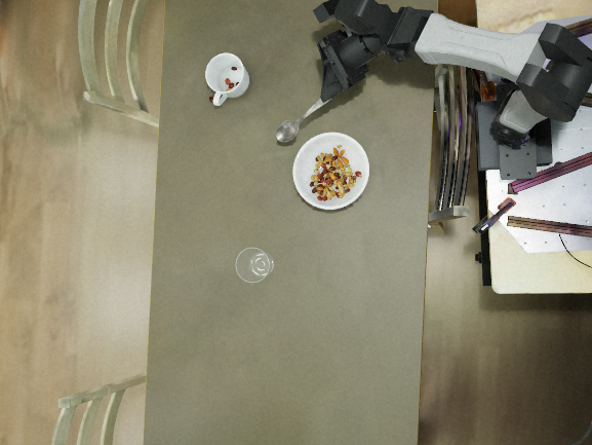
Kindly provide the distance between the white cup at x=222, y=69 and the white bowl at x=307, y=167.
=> 31cm
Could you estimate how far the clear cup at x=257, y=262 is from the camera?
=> 136cm
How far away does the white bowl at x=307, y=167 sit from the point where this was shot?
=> 134cm
